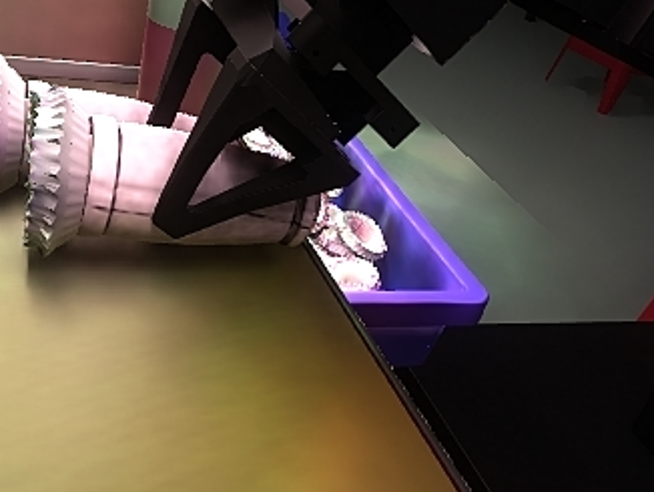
the spot at [247, 11] vs the spot at [624, 268] nearer:
the spot at [247, 11]
the spot at [448, 258] observed depth:
82.9 cm
3D distance between the spot at [550, 318] and the spot at [11, 57]:
153.3 cm
farther one between the spot at [263, 63] and the spot at [213, 326]:
the spot at [213, 326]
the spot at [550, 318] camera range:
185.1 cm
d(the spot at [263, 63], the spot at [247, 11]):
4.0 cm
